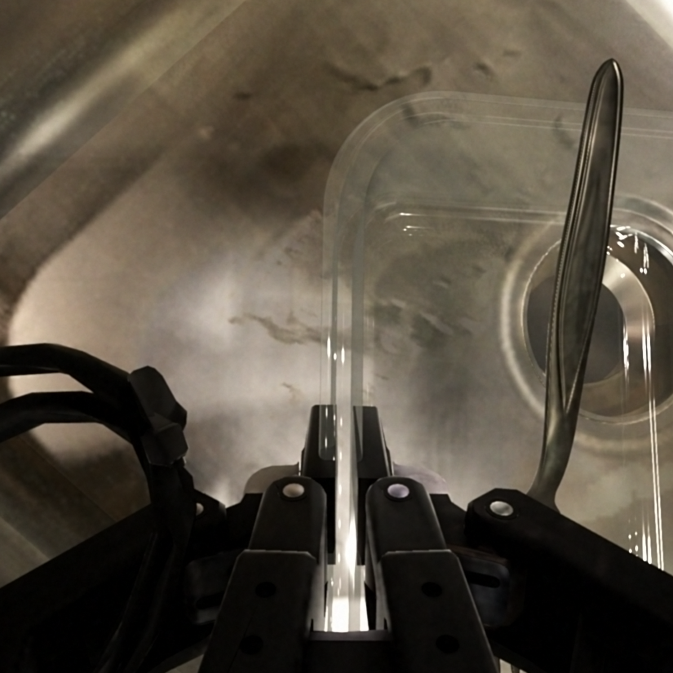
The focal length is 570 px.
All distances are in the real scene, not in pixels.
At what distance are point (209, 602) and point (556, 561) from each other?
0.197ft

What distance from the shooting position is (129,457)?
0.22m

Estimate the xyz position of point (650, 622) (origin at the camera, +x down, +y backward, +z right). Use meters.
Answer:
(0.040, -0.080, 0.044)

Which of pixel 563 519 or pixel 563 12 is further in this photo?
pixel 563 12

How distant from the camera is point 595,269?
14.5 centimetres

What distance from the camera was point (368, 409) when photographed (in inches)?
5.80

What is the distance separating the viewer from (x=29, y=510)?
0.21 metres

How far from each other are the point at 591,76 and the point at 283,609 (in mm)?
275

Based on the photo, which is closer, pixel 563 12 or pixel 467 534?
pixel 467 534

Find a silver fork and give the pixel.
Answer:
(573, 282)

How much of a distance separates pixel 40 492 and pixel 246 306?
0.10 metres

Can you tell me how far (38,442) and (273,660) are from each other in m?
0.18

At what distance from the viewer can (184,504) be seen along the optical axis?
0.220 feet

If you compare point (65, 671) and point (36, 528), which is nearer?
point (65, 671)

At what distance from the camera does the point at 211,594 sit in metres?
0.10

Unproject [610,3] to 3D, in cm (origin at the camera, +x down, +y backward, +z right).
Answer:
(-15.5, -26.4, 12.7)

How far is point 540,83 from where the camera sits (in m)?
0.26

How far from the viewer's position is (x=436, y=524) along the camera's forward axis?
0.327 feet
